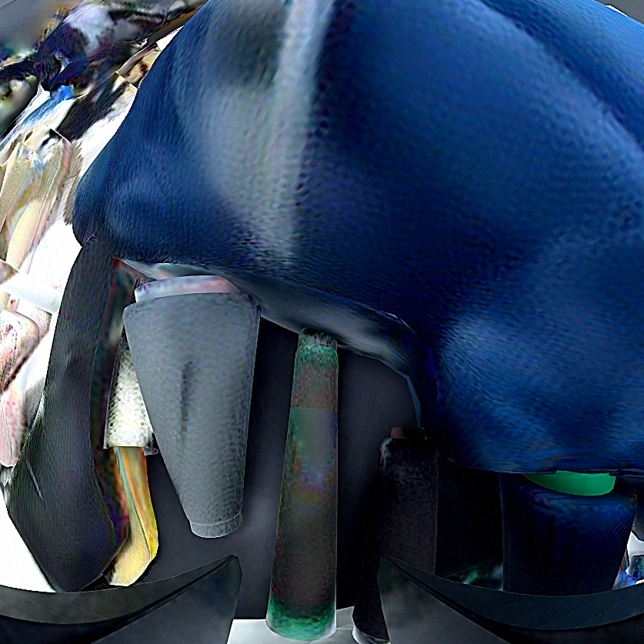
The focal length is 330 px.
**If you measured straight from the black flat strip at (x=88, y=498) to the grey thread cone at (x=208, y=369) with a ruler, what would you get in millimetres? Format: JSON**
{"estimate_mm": 99}

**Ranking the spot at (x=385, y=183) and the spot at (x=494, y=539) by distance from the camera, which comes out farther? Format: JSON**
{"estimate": "spot at (x=494, y=539)"}

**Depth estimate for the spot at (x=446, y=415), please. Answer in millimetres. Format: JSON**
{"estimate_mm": 104}

